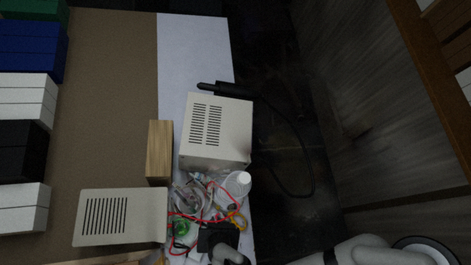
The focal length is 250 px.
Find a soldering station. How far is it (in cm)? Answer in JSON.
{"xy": [225, 130], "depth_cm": 68.3}
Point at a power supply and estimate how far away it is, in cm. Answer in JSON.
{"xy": [128, 207], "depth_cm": 57.4}
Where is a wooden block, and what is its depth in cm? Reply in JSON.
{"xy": [154, 165], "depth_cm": 61.1}
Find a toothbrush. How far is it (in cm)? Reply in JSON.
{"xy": [187, 196], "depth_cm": 66.7}
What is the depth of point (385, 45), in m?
1.243
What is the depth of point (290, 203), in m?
1.555
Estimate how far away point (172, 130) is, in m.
0.654
